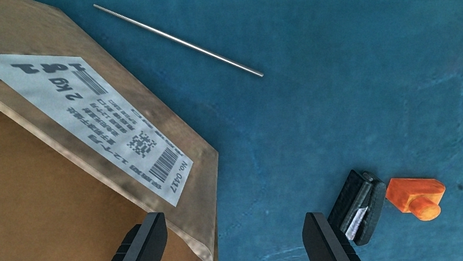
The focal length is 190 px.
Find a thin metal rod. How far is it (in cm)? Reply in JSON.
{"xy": [150, 28], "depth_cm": 18.8}
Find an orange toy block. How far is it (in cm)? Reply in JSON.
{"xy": [415, 194], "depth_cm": 24.2}
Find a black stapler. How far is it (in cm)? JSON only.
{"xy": [366, 205], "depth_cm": 25.5}
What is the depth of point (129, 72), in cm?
20.6
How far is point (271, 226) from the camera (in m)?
0.30
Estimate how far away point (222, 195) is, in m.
0.27
